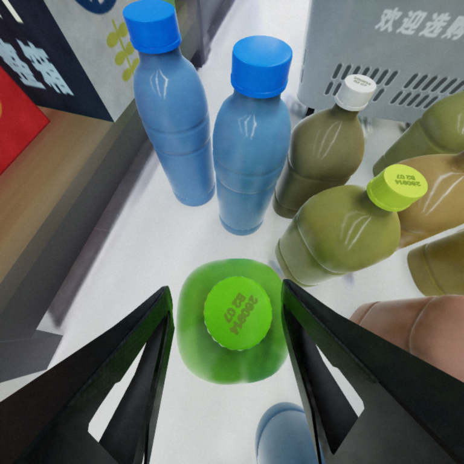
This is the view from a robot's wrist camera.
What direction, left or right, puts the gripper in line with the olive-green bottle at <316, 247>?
Right
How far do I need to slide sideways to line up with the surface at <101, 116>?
16.3 centimeters to the left
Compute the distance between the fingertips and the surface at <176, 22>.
21.7 centimeters
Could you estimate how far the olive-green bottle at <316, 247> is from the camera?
18.6 centimeters
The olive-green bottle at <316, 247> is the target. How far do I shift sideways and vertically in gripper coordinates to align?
9.0 centimeters to the right, 2.5 centimeters down
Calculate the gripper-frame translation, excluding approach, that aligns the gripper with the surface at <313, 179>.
11.7 centimeters to the right, 2.1 centimeters up
